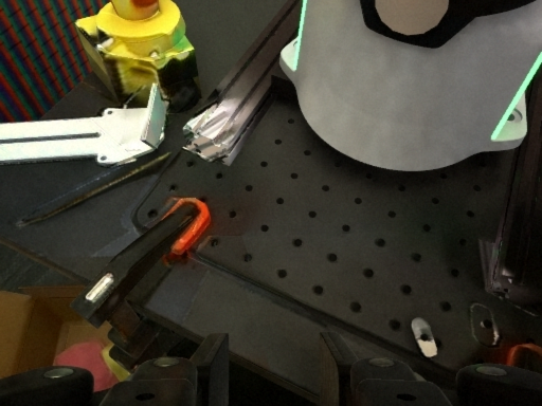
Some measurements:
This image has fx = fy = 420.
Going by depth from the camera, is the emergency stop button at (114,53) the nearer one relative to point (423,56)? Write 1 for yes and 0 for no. 0
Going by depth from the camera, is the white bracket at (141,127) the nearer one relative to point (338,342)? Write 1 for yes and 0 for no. 0
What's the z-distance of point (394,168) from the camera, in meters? 0.279 meters
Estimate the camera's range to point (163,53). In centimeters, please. 33.3 centimeters
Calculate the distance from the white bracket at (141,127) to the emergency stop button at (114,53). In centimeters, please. 6.0 centimeters
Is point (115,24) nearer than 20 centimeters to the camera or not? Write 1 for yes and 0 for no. 0
